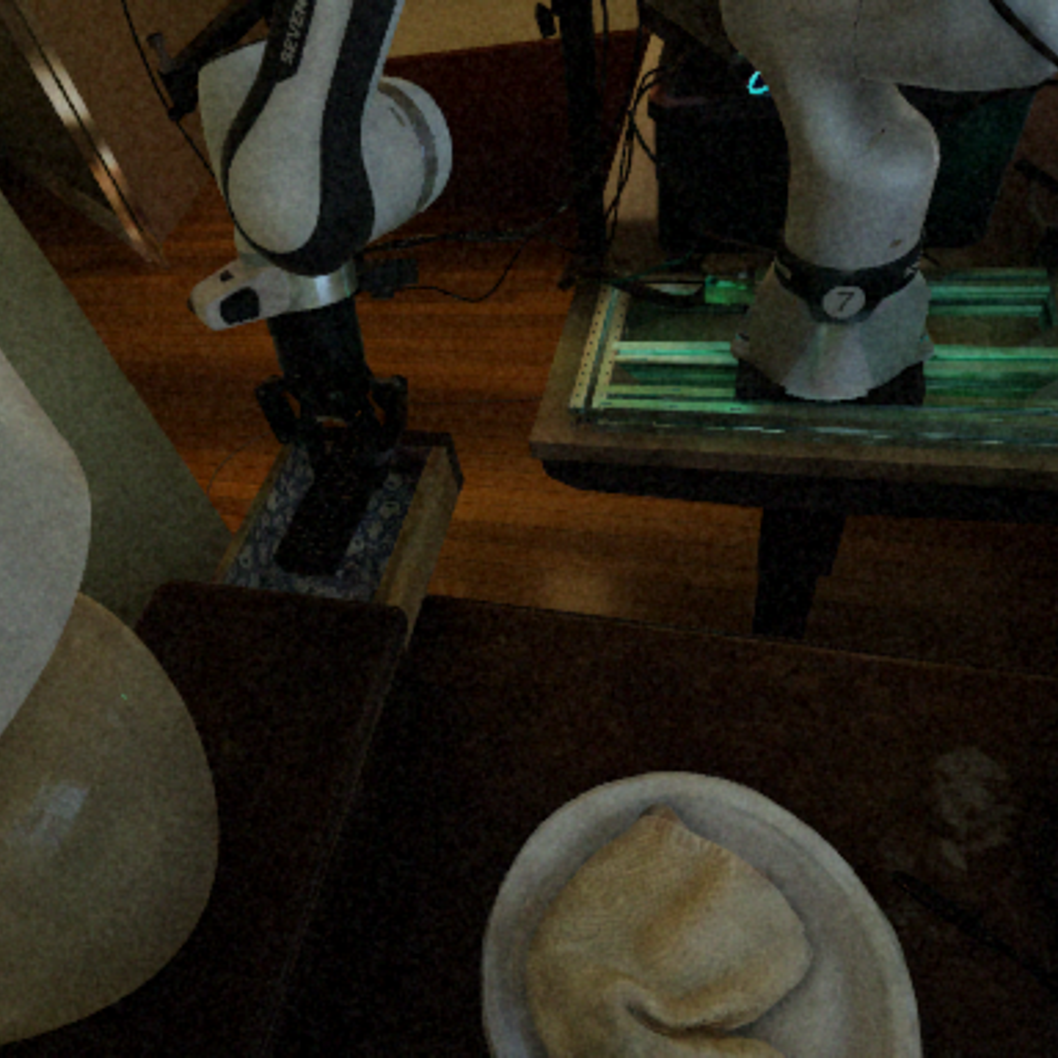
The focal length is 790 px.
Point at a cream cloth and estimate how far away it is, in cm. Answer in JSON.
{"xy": [701, 960], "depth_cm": 48.7}
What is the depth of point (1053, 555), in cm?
155.8
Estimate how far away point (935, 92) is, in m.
0.814
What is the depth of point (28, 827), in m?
0.324
